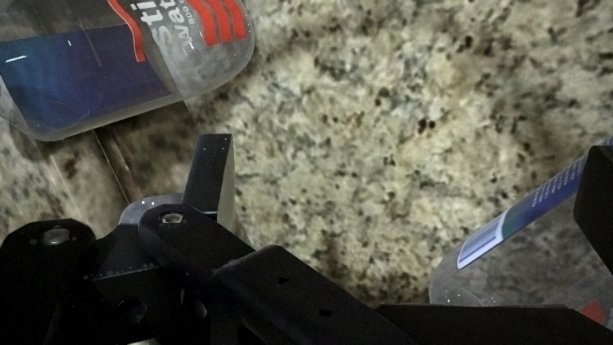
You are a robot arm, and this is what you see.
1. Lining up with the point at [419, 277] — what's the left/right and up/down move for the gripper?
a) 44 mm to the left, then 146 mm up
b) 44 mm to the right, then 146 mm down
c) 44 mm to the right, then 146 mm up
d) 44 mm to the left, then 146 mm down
b)
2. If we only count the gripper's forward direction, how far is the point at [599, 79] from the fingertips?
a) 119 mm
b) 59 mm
a)
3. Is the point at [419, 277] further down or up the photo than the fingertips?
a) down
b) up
a)
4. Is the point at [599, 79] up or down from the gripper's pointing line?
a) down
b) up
a)
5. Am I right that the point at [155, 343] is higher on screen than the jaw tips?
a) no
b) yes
a)
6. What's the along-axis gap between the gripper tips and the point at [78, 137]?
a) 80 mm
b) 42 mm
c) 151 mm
c)
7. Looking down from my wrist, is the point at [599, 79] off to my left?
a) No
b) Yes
a)
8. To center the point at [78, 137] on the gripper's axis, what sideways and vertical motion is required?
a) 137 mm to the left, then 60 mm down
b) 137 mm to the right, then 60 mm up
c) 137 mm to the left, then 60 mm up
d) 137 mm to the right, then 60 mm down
a)
